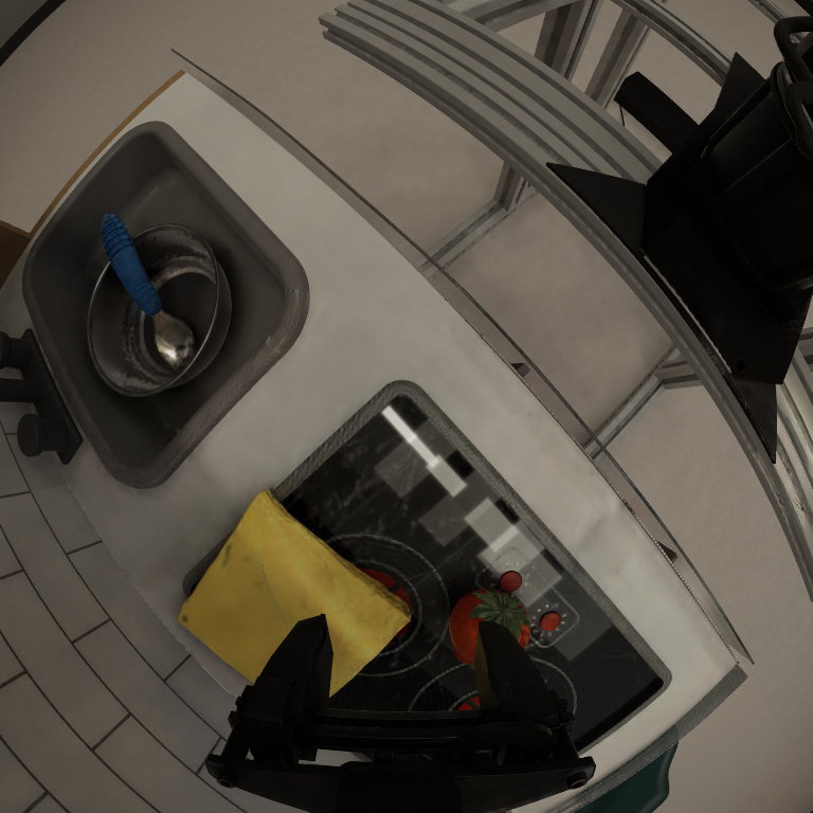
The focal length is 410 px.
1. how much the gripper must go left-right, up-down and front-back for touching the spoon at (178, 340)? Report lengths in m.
0.163 m left, 0.117 m up, 0.144 m forward.
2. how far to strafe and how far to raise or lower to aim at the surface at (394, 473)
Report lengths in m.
0.004 m left, 0.044 m up.
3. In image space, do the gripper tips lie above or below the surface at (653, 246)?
Below.
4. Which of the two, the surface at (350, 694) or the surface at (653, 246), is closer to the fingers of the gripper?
The surface at (350, 694).
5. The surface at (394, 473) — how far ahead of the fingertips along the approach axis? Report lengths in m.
0.076 m.
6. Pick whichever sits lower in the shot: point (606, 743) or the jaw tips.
Point (606, 743).
